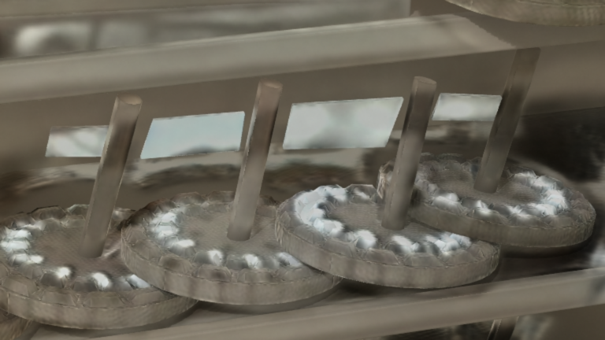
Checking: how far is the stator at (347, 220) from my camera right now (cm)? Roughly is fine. 63 centimeters
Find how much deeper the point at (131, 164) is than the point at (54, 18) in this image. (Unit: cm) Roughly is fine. 26 centimeters
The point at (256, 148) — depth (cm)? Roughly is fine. 60 centimeters
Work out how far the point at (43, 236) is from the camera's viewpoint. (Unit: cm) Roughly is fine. 62 centimeters
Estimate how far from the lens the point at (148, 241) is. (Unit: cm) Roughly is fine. 59 centimeters
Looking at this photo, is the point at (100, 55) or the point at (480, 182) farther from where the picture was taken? the point at (480, 182)
